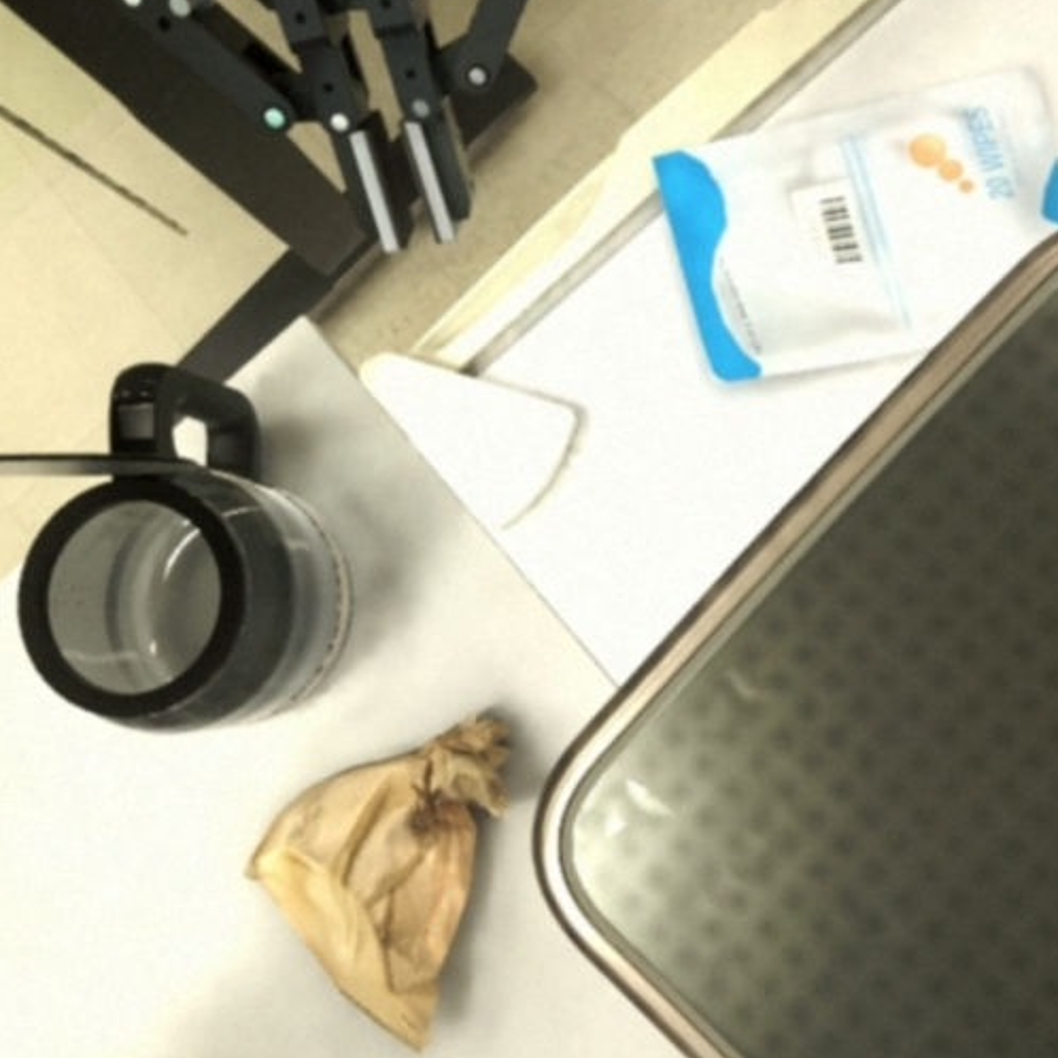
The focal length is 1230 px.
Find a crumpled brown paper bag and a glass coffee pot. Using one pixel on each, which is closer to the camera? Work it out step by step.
Crumpled brown paper bag: pixel (398, 850), depth ≈ 69.1 cm
Glass coffee pot: pixel (234, 617), depth ≈ 62.6 cm
Comparison: 62.6 < 69.1
Answer: glass coffee pot
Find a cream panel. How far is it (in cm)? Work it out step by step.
Location: (576, 219)
Edges: (712, 56), (767, 118)
Span in pixels = √((767 − 712)² + (118 − 56)²) = 83 px
Real span ≈ 4.5 cm
Depth = focal length × real span / span in pixels = 1230 × 4.5 / 83 = 66.7 cm
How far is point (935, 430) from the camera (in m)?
0.26
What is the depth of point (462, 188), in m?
0.38
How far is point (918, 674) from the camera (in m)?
0.25
